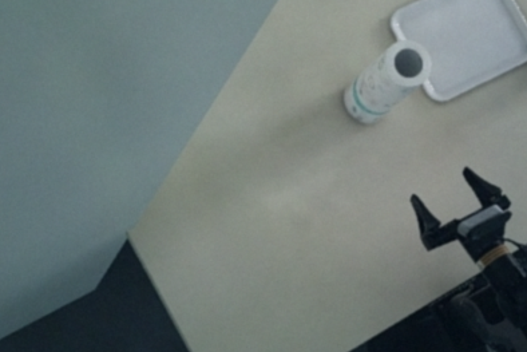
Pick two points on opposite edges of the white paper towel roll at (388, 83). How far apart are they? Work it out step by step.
Real span ≈ 8.0 cm
Opposite edges: (371, 63), (402, 98)
Span in the image = √((402 - 371)² + (98 - 63)²) = 47 px
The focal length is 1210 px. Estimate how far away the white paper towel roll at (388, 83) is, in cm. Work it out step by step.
Distance = focal length · real span / span in the image = 1210 · 8.0 / 47 = 206.0 cm
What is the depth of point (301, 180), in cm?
216.0
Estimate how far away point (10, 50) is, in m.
0.81
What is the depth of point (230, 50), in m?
1.16
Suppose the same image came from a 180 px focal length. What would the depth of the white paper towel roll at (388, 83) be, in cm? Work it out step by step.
Distance = focal length · real span / span in the image = 180 · 8.0 / 47 = 30.6 cm
